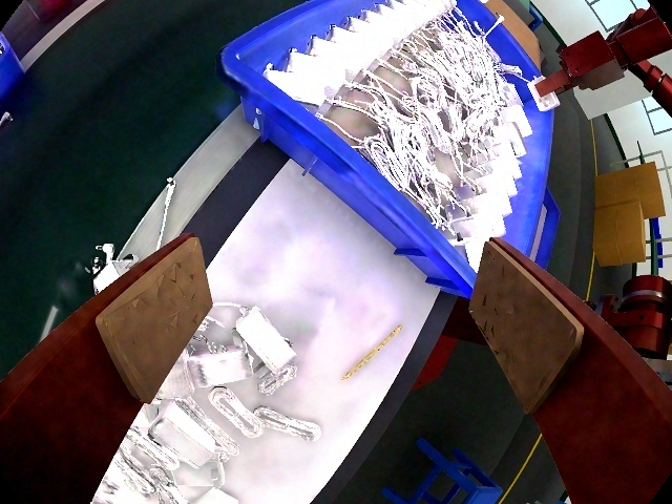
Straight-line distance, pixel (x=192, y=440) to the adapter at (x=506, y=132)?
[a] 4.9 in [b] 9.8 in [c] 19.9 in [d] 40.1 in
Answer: [c] 19.9 in
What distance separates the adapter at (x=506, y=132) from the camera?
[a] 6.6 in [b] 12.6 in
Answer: [b] 12.6 in
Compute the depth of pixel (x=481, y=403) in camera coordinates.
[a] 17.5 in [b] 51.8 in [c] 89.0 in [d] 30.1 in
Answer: [b] 51.8 in
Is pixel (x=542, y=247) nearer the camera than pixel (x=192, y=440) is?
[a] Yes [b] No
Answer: [b] No
